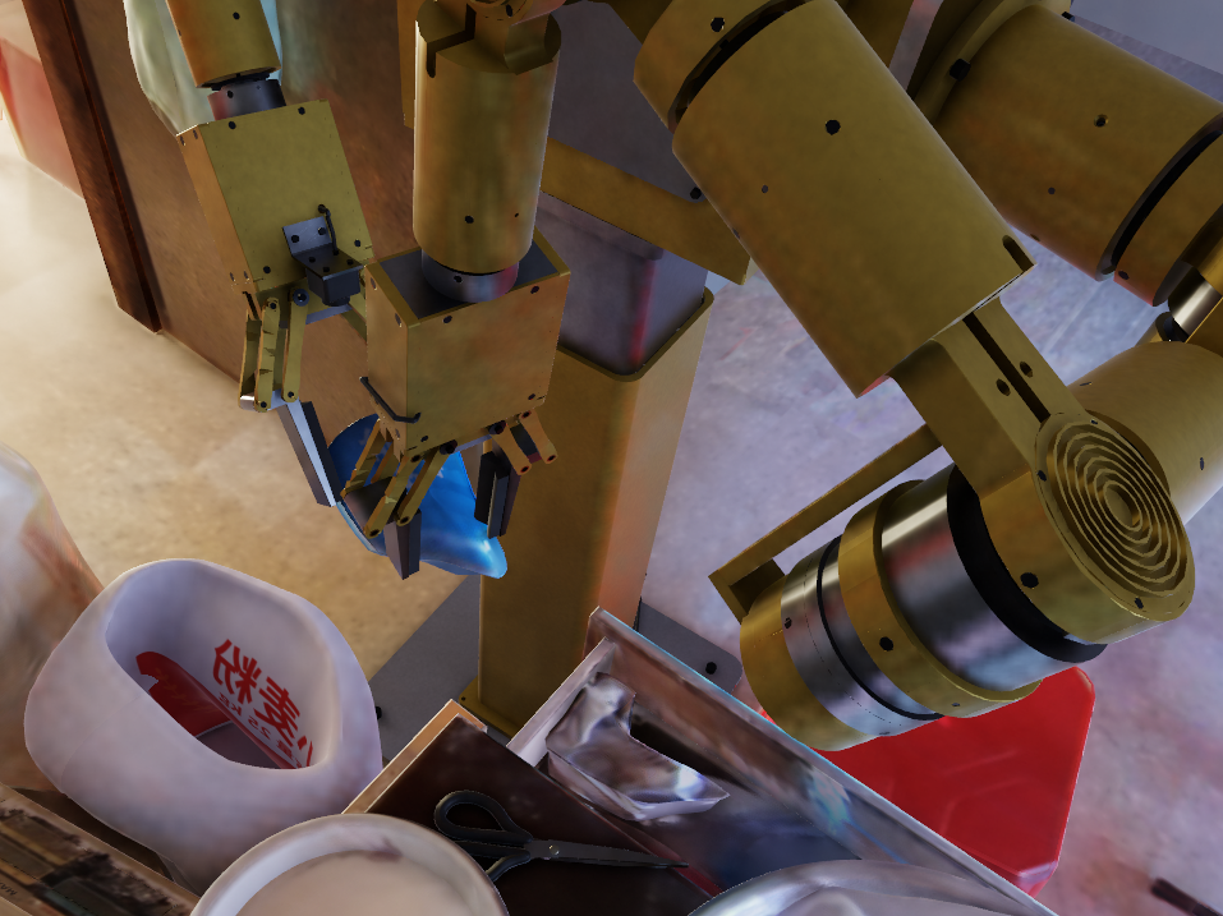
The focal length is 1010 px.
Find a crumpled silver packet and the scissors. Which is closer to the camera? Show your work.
Crumpled silver packet: pixel (647, 782), depth ≈ 83.4 cm
Scissors: pixel (545, 848), depth ≈ 71.4 cm
Depths: 71.4 < 83.4
Closer: scissors
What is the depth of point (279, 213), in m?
0.59
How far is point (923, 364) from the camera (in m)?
0.31
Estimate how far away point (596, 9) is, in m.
0.63
